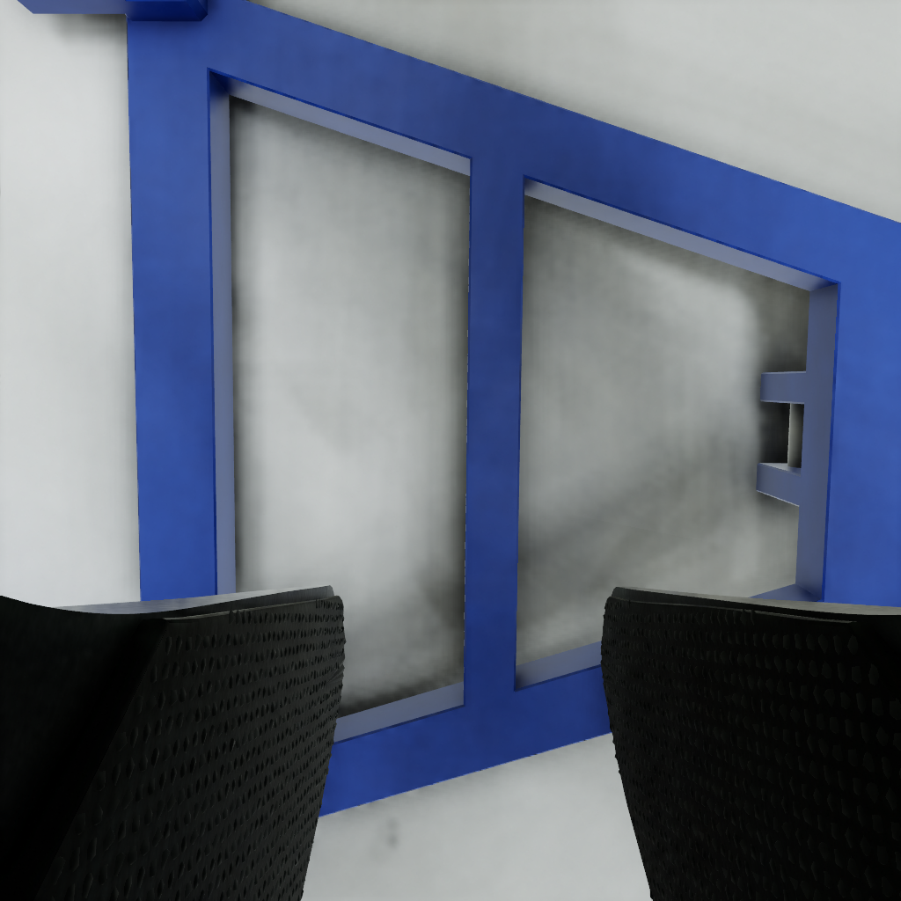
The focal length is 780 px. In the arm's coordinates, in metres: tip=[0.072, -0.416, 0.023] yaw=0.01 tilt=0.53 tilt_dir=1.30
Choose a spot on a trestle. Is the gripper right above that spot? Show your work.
Trestle: pixel (665, 181)
Spot straight below the gripper: (428, 515)
Error right in the image ≈ 0.033 m
Error up in the image ≈ 0.052 m
Image right, in the arm's axes = (cos(yaw), sin(yaw)) = (cos(0.01), sin(0.01)) = (1.000, 0.010)
Image up, in the arm's axes = (-sin(yaw), cos(yaw)) = (-0.010, 1.000)
Move = error right × image right + error up × image up = 0.033 × (1.000, 0.010) + 0.052 × (-0.010, 1.000) = (0.032, 0.052) m
New position = tip + move = (0.072, -0.416) + (0.032, 0.052) = (0.104, -0.364) m
Distance to move = √(0.032² + 0.052²) = 0.061 m
Lined up (within 0.02 m)? 0.061 ≥ 0.02, so no
